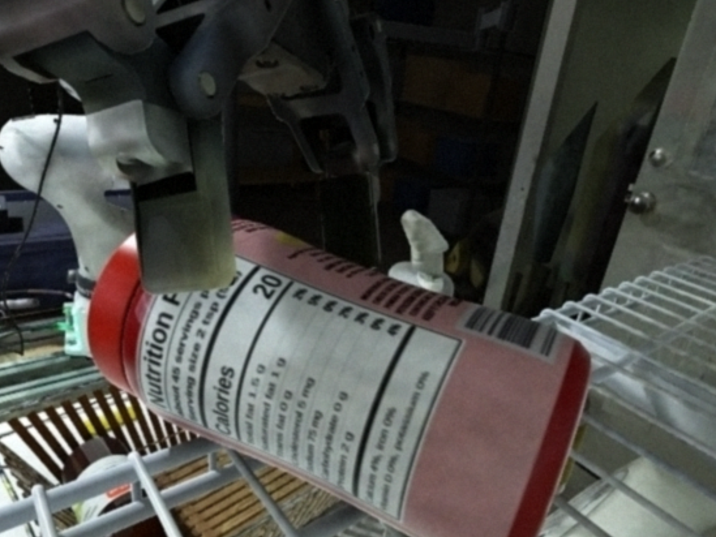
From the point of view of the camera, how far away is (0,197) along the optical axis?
3.640 feet

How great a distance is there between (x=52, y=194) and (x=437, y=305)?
797 mm

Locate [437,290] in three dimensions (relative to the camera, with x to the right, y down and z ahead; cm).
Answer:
(9.5, 2.7, 59.0)

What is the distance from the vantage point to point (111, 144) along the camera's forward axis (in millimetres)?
104

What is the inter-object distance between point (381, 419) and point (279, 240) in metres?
0.063

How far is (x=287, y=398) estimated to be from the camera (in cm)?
12.1

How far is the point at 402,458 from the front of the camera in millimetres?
108

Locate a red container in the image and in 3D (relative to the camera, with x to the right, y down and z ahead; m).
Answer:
(423, 400), at (0.014, 0.029, 0.109)

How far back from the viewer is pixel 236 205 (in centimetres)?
129.6

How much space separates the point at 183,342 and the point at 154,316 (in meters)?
0.011

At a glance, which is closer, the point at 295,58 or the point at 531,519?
the point at 531,519

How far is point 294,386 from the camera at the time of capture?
120mm

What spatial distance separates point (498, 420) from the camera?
0.102 meters

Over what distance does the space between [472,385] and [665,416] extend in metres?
0.198

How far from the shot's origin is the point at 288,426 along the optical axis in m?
0.122

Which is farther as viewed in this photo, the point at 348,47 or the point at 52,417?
the point at 52,417

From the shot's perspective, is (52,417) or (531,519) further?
(52,417)

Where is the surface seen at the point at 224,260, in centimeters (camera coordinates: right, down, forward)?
(-2.9, -0.2, 11.4)
